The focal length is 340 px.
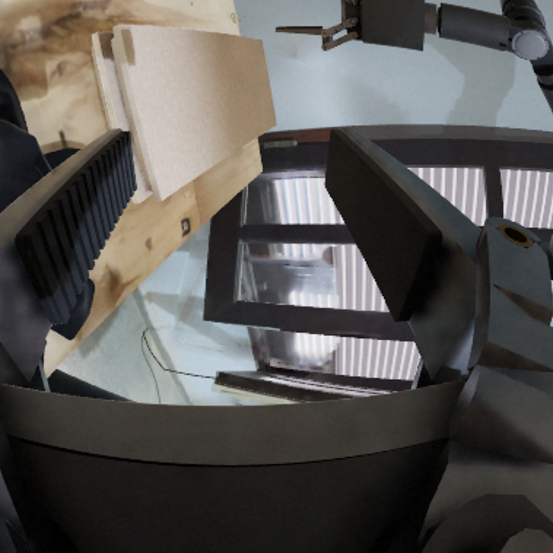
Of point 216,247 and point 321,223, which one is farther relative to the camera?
point 216,247

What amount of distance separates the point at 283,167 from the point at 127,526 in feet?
2.797

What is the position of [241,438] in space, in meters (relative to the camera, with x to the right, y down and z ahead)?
(-0.002, 0.012, 0.023)

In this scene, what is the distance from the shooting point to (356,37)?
0.343m

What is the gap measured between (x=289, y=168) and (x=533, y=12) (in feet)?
2.131

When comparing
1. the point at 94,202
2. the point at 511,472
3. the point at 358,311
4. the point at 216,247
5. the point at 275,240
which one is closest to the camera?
the point at 511,472

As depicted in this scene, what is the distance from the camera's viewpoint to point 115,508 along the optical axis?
0.017 meters

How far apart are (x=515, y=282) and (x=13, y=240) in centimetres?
6.9

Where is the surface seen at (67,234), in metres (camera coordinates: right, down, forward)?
(-0.041, -0.008, 0.056)

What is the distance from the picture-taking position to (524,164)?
0.610 meters

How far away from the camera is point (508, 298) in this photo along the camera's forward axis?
0.030 meters

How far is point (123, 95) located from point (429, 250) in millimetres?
225

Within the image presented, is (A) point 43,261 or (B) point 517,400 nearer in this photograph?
(B) point 517,400

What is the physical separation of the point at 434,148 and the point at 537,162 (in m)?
0.271

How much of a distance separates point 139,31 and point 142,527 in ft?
0.831

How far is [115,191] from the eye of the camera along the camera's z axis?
0.269 feet

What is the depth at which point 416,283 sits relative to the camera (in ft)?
0.182

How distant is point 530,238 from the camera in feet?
0.130

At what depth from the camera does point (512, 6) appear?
9.77 inches

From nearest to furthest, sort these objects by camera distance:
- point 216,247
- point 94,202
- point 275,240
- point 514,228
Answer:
point 514,228, point 94,202, point 275,240, point 216,247

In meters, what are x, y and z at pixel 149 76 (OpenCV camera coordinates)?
(-0.086, -0.137, 0.191)

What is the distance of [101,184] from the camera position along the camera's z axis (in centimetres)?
7.2

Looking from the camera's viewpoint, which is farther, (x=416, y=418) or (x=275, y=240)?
(x=275, y=240)
